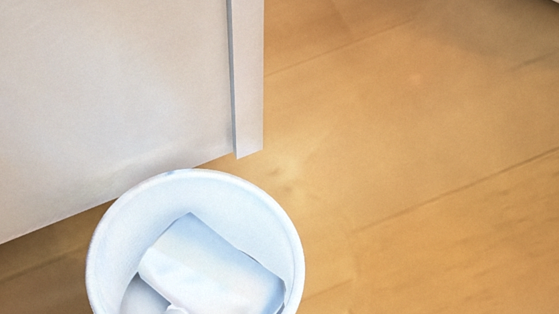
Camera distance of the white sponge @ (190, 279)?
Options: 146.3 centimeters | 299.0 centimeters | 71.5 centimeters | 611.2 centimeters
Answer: 71.5 centimeters
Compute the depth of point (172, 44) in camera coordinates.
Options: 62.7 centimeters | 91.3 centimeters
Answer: 62.7 centimeters
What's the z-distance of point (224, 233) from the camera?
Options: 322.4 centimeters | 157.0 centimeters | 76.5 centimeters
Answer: 76.5 centimeters
